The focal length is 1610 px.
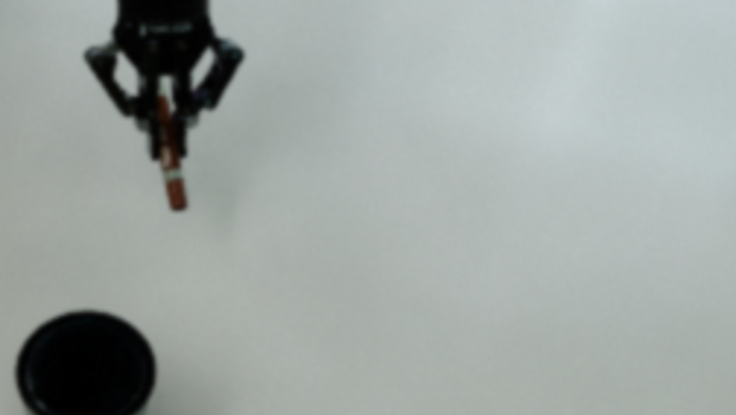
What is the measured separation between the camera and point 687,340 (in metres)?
1.429

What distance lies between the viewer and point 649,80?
1.598 metres

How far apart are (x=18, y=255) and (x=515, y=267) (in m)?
0.438

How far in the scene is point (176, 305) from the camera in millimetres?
1378

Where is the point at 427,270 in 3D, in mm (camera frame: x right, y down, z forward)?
(53, 56, 1434)

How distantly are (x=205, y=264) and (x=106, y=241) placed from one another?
0.089 metres

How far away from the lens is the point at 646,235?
1.489 metres

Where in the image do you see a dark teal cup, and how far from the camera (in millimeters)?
(100,366), 1310 millimeters

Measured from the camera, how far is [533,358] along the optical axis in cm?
139.6

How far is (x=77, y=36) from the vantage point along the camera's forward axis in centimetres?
153.0

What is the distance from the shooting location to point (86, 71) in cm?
150.8

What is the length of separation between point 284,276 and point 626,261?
12.42 inches

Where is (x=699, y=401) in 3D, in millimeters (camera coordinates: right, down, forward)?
(289, 169, 1394)

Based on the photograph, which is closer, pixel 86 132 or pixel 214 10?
pixel 86 132

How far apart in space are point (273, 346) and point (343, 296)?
0.265 ft

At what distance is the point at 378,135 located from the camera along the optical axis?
1.512 m

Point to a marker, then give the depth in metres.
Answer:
(167, 144), 1.372 metres
